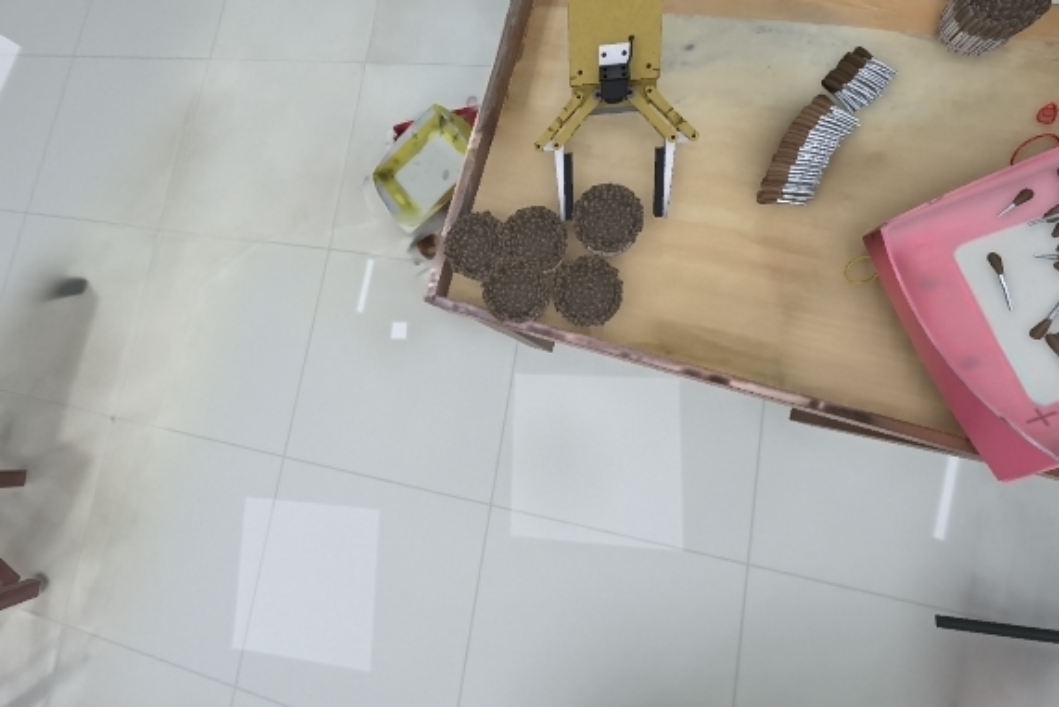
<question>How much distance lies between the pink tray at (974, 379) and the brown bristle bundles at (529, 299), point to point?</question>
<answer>About 0.392 meters.</answer>
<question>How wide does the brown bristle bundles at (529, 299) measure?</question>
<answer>About 0.072 meters.</answer>
